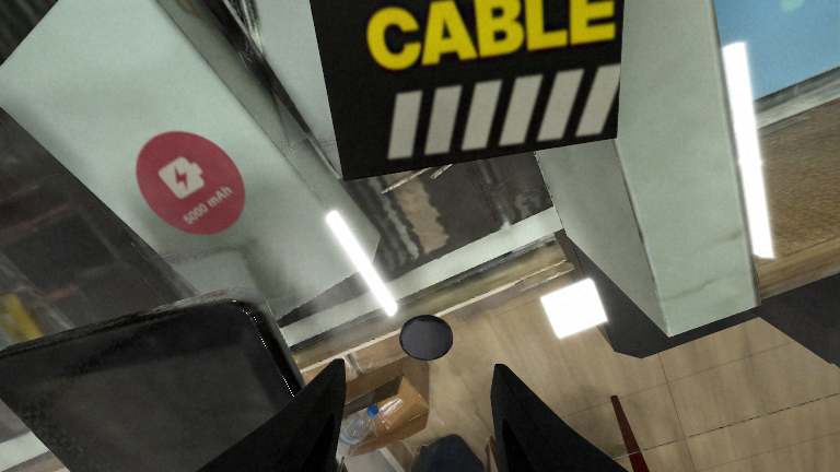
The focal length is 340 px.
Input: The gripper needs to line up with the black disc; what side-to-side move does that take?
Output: 4 mm to the right or so.
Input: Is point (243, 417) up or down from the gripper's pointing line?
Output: Move the gripper down.
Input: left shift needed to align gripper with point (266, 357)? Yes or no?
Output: yes
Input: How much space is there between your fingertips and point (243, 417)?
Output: approx 79 mm
